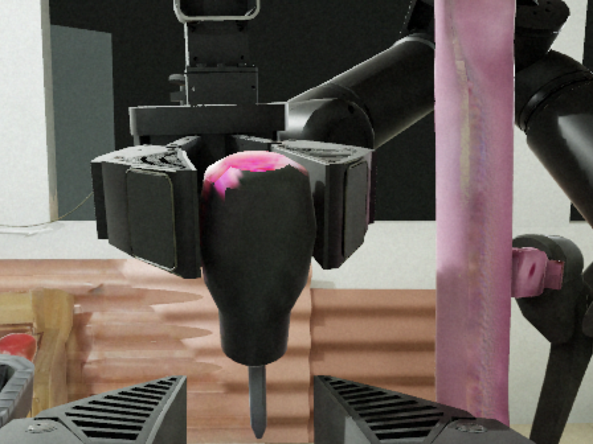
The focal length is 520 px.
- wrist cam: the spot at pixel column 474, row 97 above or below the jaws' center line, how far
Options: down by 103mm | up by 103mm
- up by 103mm
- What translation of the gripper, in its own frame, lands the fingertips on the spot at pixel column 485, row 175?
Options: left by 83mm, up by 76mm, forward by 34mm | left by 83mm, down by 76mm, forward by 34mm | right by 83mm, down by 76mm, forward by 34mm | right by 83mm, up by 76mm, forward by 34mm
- right by 83mm, up by 76mm, forward by 34mm
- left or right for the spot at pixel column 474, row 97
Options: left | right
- right
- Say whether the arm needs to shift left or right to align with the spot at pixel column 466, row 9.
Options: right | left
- right
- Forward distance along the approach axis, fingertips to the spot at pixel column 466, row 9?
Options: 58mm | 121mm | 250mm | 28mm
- 28mm
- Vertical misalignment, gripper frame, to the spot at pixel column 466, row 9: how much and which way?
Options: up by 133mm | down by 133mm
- up by 133mm
